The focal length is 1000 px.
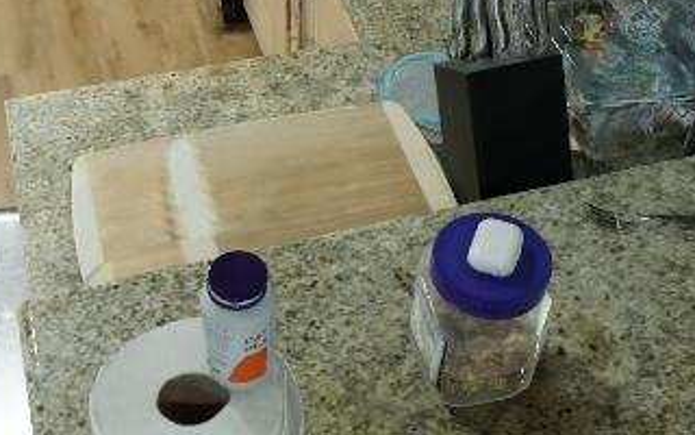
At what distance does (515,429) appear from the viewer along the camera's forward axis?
100.4cm

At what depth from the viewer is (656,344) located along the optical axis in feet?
3.537

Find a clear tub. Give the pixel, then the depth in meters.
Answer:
[496,349], 0.937 meters

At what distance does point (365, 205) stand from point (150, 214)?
279mm

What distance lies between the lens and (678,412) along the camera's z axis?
1.024m

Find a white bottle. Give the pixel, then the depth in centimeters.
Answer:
[250, 355], 66.5 centimeters

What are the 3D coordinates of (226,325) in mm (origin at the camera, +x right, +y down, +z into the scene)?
(-77, 68, 638)

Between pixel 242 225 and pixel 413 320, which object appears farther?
pixel 242 225

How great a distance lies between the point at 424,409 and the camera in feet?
3.329

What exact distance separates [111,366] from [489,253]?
36.0 cm

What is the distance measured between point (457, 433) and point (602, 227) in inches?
13.28

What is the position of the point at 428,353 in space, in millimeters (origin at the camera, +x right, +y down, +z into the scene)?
(80, 134, 985)

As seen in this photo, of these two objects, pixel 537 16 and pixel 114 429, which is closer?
pixel 114 429

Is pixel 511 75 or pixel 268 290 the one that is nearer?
pixel 268 290

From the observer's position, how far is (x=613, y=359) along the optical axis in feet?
3.488

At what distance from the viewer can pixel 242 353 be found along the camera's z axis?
0.661m

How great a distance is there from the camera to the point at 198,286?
3.632 ft

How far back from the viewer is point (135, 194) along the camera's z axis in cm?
131.8

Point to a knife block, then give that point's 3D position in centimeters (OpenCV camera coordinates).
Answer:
(500, 103), at (18.9, -14.1, 123.8)

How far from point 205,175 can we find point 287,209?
0.416 ft
